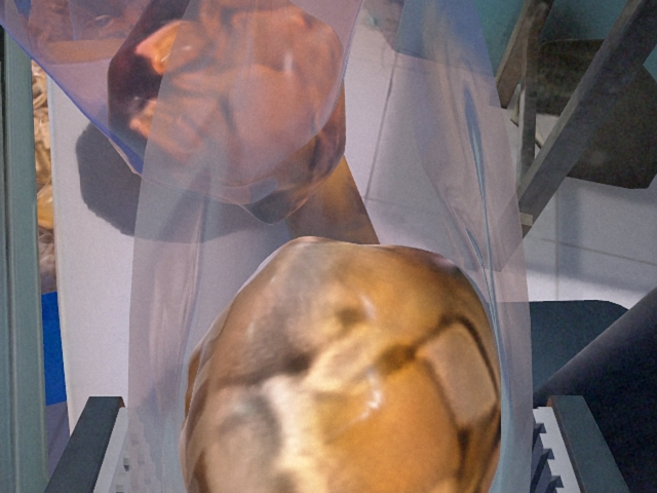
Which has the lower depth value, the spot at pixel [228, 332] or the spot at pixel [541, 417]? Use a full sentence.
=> In this photo, of the spot at pixel [228, 332] and the spot at pixel [541, 417], the one closer to the camera is the spot at pixel [541, 417].
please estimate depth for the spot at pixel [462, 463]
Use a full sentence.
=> The spot at pixel [462, 463] appears at a camera distance of 18.8 cm.
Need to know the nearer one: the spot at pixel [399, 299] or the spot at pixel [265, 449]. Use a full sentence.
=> Of the spot at pixel [399, 299] and the spot at pixel [265, 449], the one in front from the camera's view is the spot at pixel [265, 449].
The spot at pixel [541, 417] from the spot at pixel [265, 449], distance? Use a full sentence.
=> Measured point to point, the spot at pixel [541, 417] and the spot at pixel [265, 449] are 9.8 cm apart.
